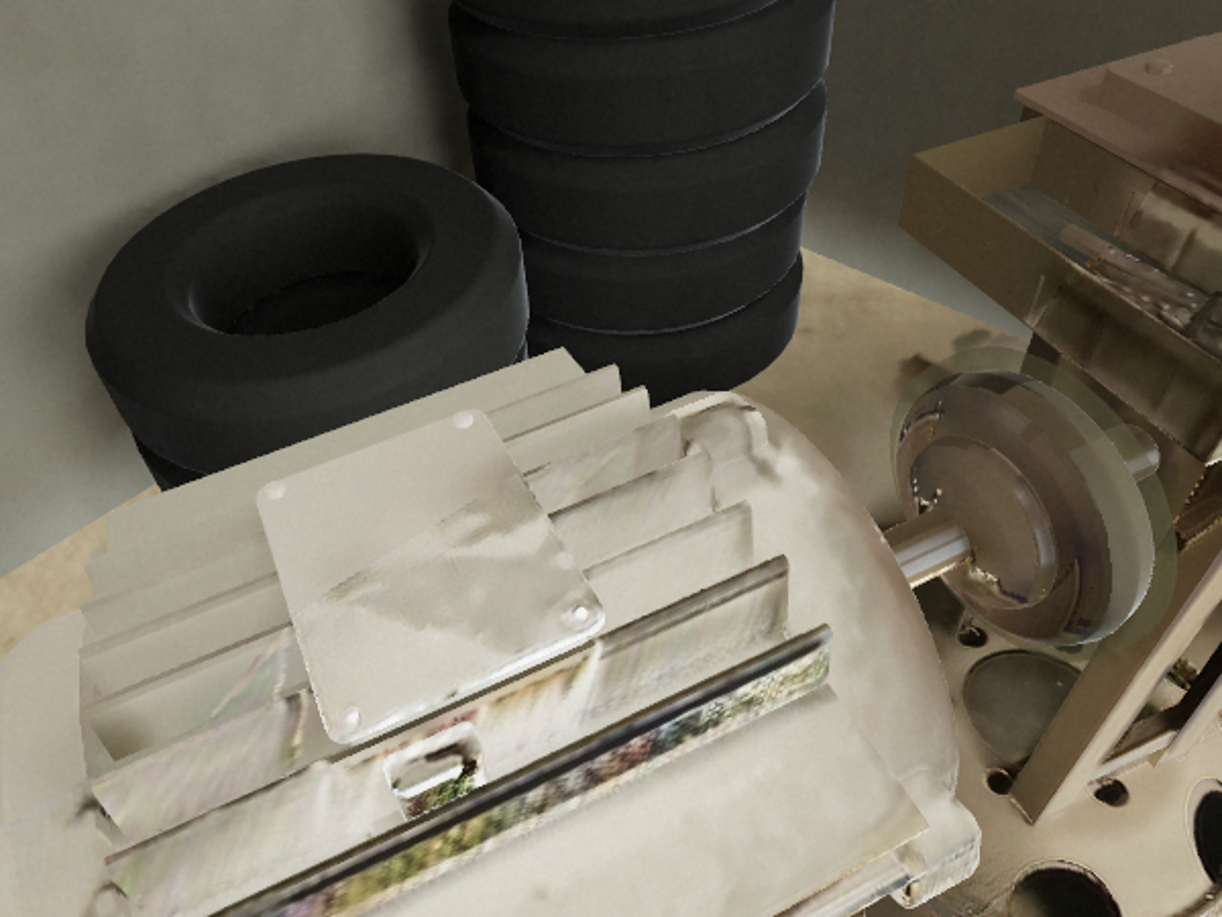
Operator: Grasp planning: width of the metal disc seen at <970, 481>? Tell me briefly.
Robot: The real-world width of the metal disc seen at <970, 481> is close to 99 mm.
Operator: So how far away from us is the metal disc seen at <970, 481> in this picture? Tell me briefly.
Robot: The metal disc seen at <970, 481> has a depth from the camera of 289 mm.
